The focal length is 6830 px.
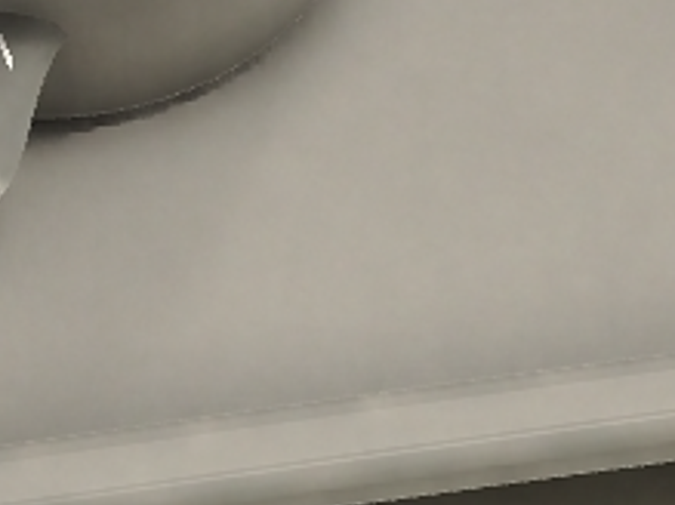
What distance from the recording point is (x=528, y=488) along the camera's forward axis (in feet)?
2.653

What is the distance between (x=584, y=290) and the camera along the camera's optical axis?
81.9cm

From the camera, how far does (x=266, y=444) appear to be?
2.542ft

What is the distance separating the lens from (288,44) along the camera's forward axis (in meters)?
0.840

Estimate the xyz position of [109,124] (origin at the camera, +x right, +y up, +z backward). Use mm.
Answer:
(-28, 16, -832)

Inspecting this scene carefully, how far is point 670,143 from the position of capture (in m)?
0.832

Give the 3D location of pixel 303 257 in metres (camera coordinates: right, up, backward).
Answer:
(-0.004, -0.001, -0.821)

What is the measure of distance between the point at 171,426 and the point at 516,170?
73 mm

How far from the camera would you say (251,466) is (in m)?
0.773

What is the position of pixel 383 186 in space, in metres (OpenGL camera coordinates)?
(0.006, 0.008, -0.828)

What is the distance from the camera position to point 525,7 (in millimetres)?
844

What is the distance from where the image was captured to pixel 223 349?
813 millimetres

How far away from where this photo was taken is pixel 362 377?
2.661 ft
